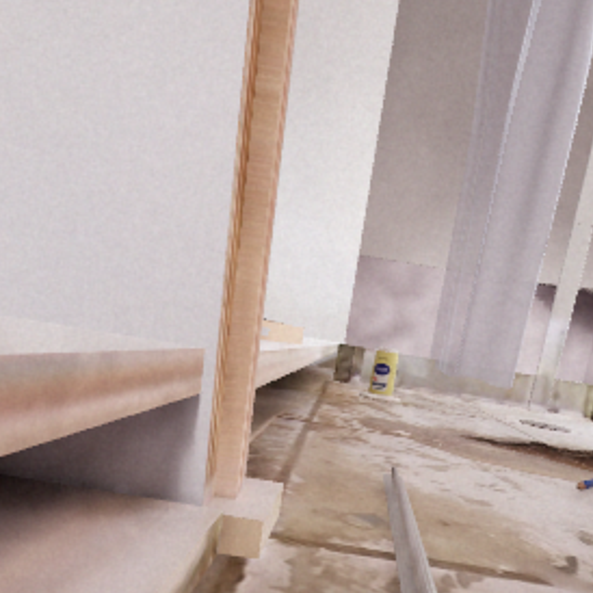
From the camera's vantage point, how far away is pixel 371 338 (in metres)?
1.932

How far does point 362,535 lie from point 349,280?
132.8 centimetres

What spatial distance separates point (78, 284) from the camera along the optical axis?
0.181 m

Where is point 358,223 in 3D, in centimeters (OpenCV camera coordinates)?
(19.4, -16.7, 152.8)

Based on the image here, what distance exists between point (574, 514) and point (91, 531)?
0.291 metres

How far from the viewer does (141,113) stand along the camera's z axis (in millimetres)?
183

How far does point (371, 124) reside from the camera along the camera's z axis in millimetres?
1554

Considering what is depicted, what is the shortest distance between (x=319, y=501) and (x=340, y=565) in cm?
7.5

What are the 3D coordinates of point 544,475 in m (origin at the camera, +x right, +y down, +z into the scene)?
(0.221, 0.159, 0.379)

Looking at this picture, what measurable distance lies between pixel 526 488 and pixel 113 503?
0.301 metres

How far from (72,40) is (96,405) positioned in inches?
5.16

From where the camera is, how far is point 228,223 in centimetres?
17.6

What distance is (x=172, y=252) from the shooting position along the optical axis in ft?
0.584

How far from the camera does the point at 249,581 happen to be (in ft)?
0.480

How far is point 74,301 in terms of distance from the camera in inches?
7.11

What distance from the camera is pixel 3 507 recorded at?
0.483 feet

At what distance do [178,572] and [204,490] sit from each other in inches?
1.88

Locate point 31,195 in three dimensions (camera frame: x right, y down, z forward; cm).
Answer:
(-8.6, -2.6, 18.6)
